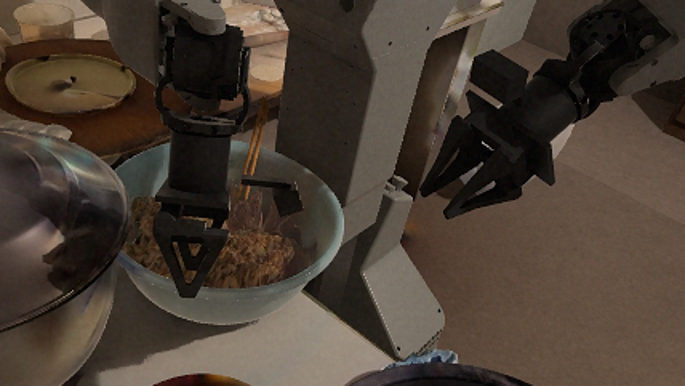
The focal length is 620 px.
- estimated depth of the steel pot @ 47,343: 59.8 cm.
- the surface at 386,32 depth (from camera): 92.9 cm.
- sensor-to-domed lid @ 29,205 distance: 59.0 cm.
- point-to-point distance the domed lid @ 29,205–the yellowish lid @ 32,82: 52.5 cm.
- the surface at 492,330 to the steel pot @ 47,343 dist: 170.3 cm.
